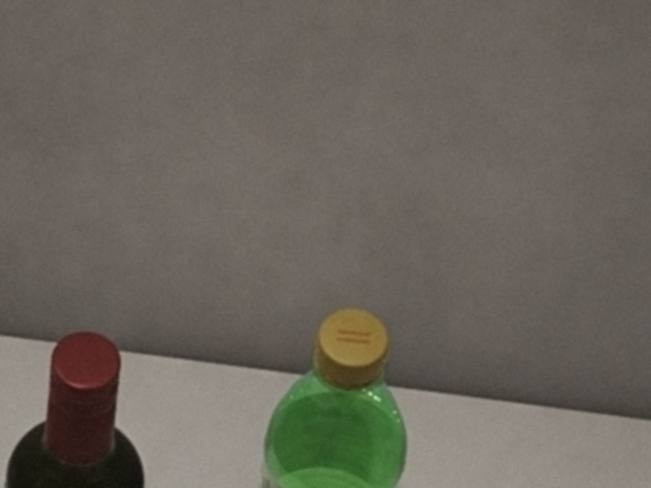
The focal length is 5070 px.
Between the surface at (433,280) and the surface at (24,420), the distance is 0.2 m.
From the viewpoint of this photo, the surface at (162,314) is 2.4 m away.
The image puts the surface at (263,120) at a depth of 2.3 m.
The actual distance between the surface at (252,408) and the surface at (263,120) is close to 0.2 m.
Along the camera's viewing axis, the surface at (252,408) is 2.4 m out.
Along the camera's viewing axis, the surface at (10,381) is 2.4 m out.
